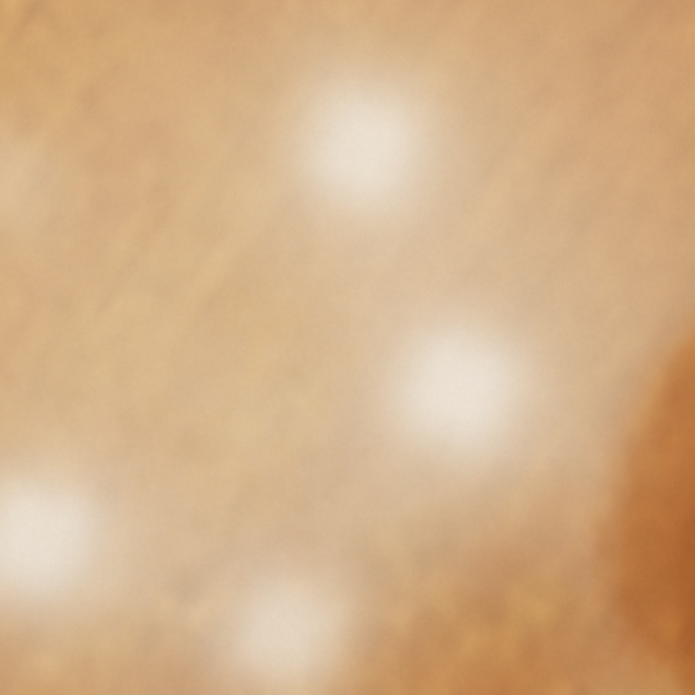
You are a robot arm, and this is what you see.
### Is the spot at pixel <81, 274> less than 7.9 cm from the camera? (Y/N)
N

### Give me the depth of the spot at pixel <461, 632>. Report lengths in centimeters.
Depth: 18.4 cm.

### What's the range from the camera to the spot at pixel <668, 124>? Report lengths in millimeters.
I'd estimate 190 mm.

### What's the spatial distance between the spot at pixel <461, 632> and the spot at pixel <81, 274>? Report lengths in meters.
Estimated: 0.075 m.

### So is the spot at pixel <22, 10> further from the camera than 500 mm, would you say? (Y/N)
N

